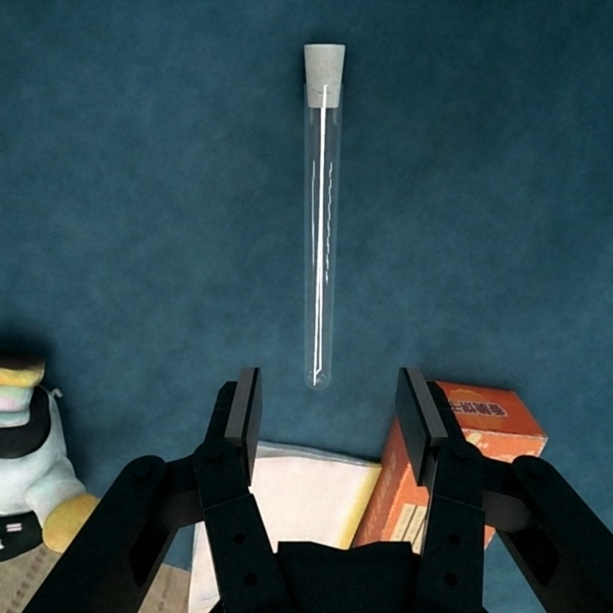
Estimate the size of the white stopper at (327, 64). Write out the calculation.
Physical span ≈ 1.8 cm
Endpoints: (305, 64), (343, 64)
Apparent span = 343 − 305 = 38 px
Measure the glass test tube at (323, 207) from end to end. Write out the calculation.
Physical span ≈ 18.8 cm
Endpoints: (323, 84), (323, 388)
Apparent span = 388 − 84 = 304 px
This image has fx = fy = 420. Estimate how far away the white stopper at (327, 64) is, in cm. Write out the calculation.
Distance from the camera = focal length × physical span ÷ apparent span = 420 × 1.8 ÷ 38 = 19.9 cm
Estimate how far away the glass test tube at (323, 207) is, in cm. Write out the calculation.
Distance from the camera = focal length × physical span ÷ apparent span = 420 × 18.8 ÷ 304 = 26.0 cm
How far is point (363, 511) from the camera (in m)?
0.382
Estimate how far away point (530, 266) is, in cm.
27.5
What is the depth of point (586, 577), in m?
0.091
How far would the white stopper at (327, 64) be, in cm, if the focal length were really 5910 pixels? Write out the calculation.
Distance from the camera = focal length × physical span ÷ apparent span = 5910 × 1.8 ÷ 38 = 279.9 cm
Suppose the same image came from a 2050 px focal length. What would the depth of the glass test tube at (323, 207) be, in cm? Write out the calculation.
Distance from the camera = focal length × physical span ÷ apparent span = 2050 × 18.8 ÷ 304 = 126.8 cm
